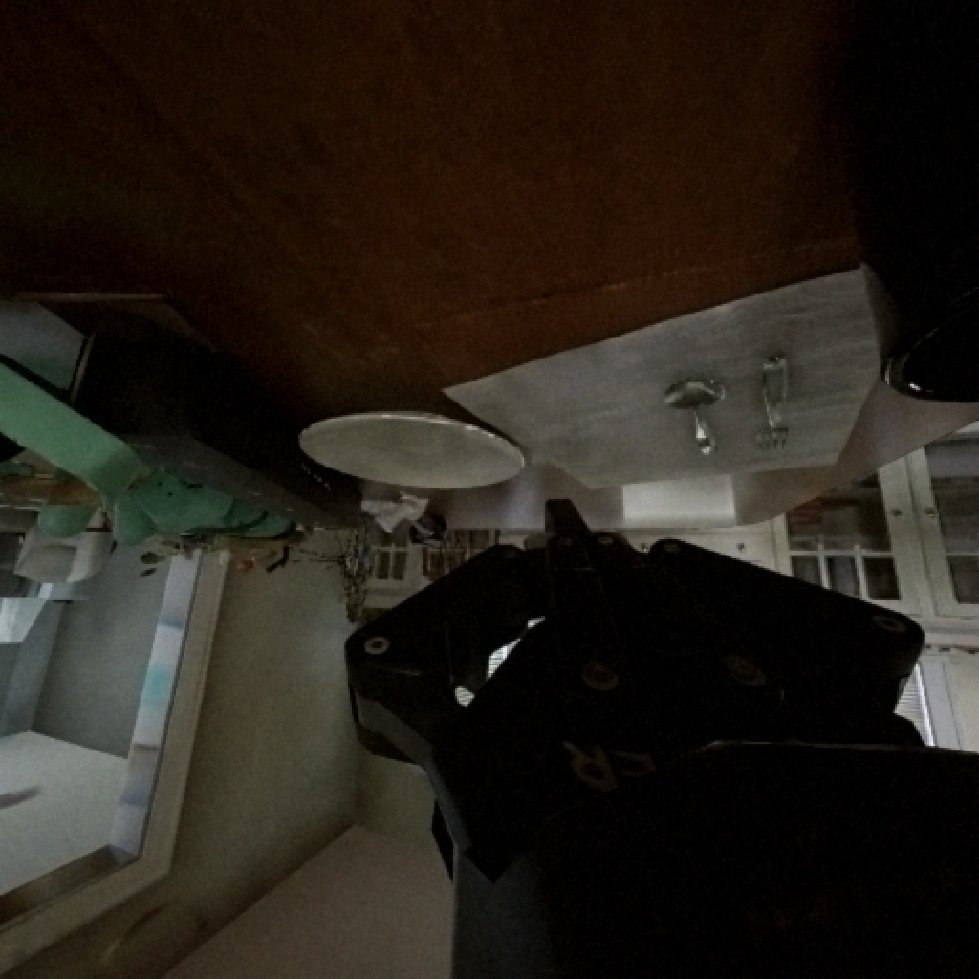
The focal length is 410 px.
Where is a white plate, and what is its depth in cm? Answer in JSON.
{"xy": [369, 448], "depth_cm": 45.2}
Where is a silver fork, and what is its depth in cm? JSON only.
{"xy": [779, 379], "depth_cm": 28.1}
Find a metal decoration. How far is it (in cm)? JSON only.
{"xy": [358, 597], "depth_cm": 77.7}
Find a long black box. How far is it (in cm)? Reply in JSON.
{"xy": [209, 435], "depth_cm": 28.4}
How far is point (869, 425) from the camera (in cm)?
36.2
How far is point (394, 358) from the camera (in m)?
0.288
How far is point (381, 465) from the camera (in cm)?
48.6
